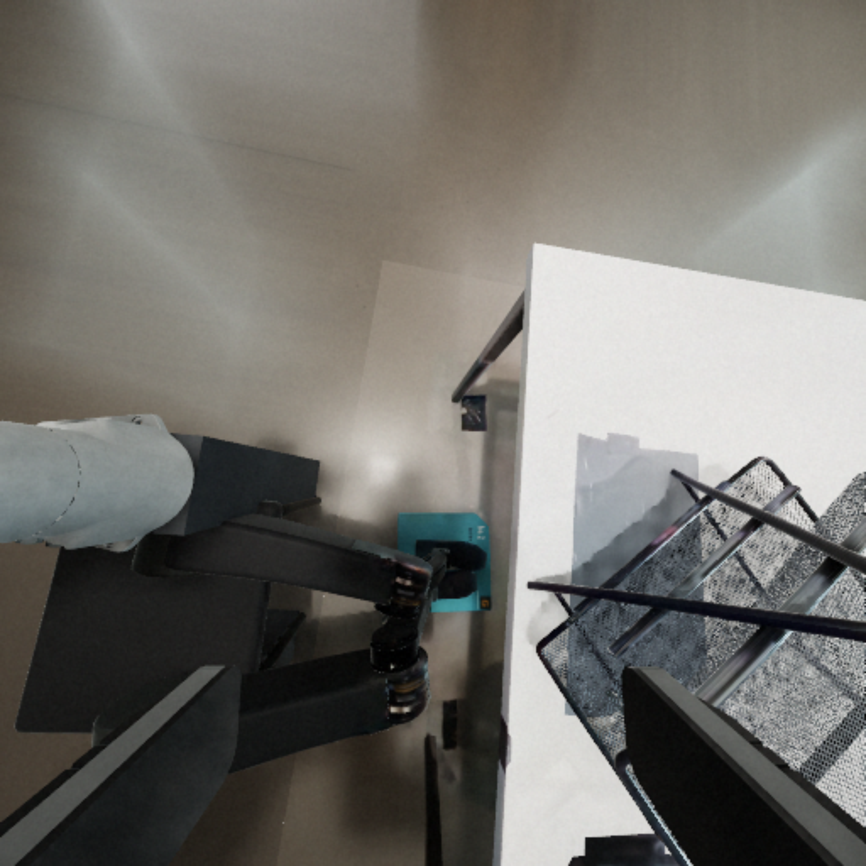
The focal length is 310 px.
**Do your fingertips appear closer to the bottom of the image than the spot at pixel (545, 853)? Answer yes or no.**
No

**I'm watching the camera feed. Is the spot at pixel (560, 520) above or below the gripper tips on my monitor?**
Above

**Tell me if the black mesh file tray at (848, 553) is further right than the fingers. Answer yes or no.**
Yes

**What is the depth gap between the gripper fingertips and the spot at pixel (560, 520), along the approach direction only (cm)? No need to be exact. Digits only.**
34

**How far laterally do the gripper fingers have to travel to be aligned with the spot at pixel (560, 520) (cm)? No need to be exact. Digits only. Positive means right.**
17

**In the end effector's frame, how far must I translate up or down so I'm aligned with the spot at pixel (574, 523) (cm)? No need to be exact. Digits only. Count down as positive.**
2

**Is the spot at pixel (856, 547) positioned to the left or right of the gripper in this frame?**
right

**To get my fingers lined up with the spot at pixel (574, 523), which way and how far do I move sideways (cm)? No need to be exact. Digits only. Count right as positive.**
19

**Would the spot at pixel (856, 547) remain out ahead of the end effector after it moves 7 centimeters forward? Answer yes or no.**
Yes

